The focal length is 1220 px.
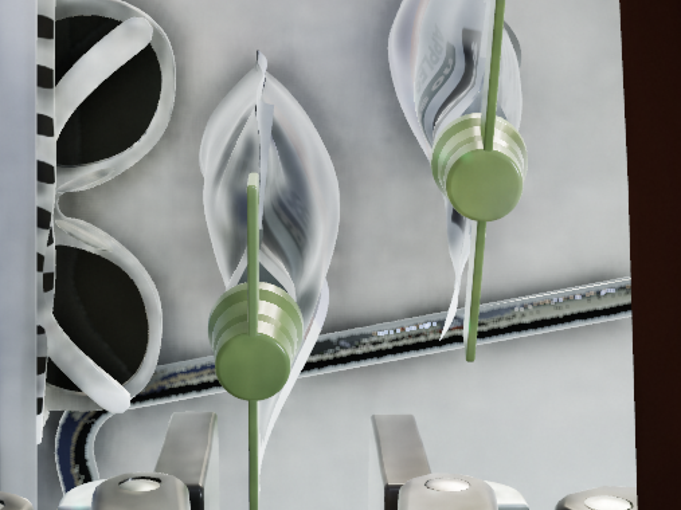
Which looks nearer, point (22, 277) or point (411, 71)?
point (22, 277)

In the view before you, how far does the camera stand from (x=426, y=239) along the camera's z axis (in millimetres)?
343

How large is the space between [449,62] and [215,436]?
3.93 inches

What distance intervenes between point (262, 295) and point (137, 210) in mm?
128

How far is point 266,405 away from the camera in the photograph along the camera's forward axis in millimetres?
252

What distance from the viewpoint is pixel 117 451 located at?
14.26 inches

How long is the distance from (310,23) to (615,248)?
0.349 ft

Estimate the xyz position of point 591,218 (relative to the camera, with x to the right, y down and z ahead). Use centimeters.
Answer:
(7.0, -1.0, 34.2)

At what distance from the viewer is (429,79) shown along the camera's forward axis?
0.254 metres

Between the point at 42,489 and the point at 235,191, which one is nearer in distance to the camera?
the point at 235,191

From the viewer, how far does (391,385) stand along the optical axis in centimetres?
35.8

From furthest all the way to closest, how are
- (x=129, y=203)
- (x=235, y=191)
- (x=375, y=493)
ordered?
(x=129, y=203), (x=235, y=191), (x=375, y=493)

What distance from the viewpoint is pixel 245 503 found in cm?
37.0

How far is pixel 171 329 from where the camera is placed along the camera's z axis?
13.75 inches

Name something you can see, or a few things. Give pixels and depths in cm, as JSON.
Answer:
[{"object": "snack pouch", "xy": [472, 93], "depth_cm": 22.9}]

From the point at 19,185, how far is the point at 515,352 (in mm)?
187

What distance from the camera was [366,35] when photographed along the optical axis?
0.323m

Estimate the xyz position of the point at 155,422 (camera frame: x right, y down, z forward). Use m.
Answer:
(-0.055, 0.049, 0.359)
